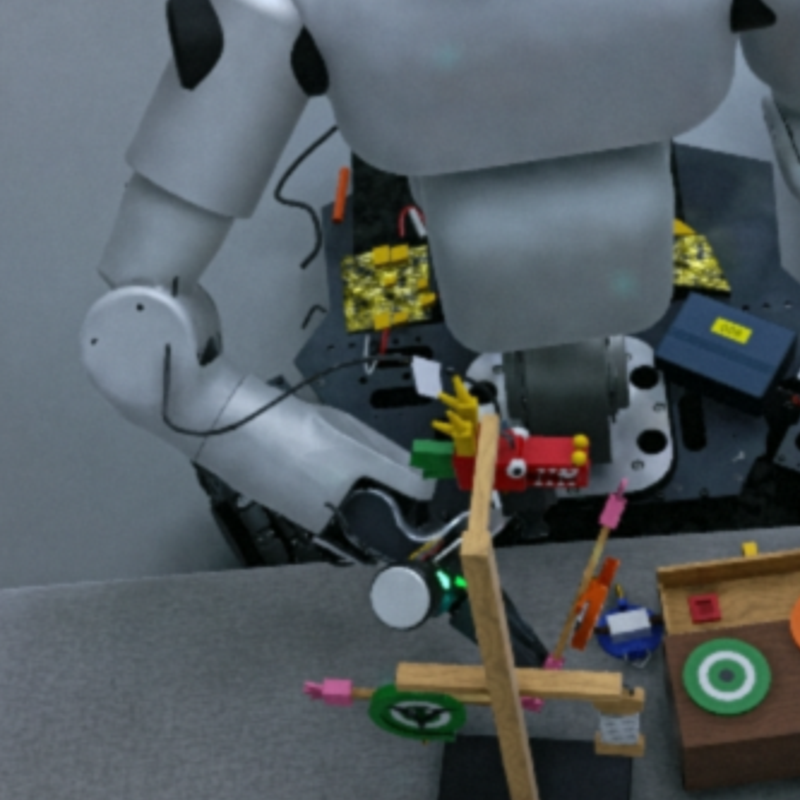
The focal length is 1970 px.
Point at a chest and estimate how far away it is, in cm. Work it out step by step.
Location: (779, 741)
Edges: (768, 552), (798, 775)
Apparent size = sqrt((798 - 768)**2 + (775 - 552)**2) = 225 px
True size ~ 15.5 cm
Depth = focal length * true size / apparent size = 1970 * 15.5 / 225 = 135.7 cm
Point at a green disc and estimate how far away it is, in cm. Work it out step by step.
Location: (712, 683)
Edges: (682, 677), (770, 677)
Apparent size = 770 - 682 = 88 px
True size ~ 5.6 cm
Depth = focal length * true size / apparent size = 1970 * 5.6 / 88 = 125.4 cm
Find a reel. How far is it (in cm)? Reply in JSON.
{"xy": [625, 714], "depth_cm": 117.6}
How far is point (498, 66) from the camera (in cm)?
118.4
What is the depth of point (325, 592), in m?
1.447
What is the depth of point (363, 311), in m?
1.854
